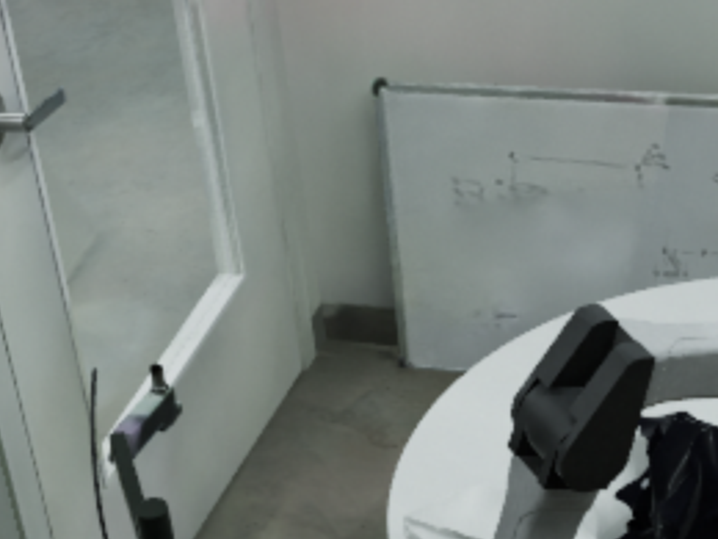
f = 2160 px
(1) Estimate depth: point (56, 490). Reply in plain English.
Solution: From where the picture was taken, point (56, 490) is about 3.16 m away.
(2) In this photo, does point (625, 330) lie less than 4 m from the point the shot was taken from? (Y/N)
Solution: Y
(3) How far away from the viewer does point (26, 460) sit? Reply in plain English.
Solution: Point (26, 460) is at a depth of 3.06 m.
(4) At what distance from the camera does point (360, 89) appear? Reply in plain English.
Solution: Seen from the camera, point (360, 89) lies at a depth of 3.78 m.
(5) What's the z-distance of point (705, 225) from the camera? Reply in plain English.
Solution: Point (705, 225) is at a depth of 3.65 m.
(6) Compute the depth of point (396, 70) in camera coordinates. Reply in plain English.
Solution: In this image, the depth of point (396, 70) is roughly 3.73 m.
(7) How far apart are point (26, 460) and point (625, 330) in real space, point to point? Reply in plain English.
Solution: The 3D distance between point (26, 460) and point (625, 330) comes to 1.52 m.
